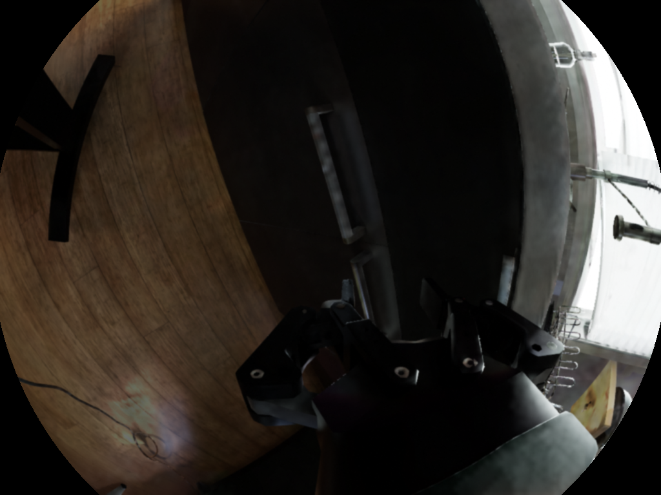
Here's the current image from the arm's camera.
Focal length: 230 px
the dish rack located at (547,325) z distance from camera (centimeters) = 39.3
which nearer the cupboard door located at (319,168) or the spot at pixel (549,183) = spot at pixel (549,183)
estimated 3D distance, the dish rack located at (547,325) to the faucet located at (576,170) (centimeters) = 40.8
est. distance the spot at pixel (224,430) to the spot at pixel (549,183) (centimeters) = 148.4
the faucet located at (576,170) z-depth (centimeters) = 33.1
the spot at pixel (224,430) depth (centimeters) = 89.3
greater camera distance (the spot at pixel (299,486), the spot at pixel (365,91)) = spot at pixel (299,486)
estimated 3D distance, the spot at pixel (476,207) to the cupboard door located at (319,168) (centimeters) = 21.4
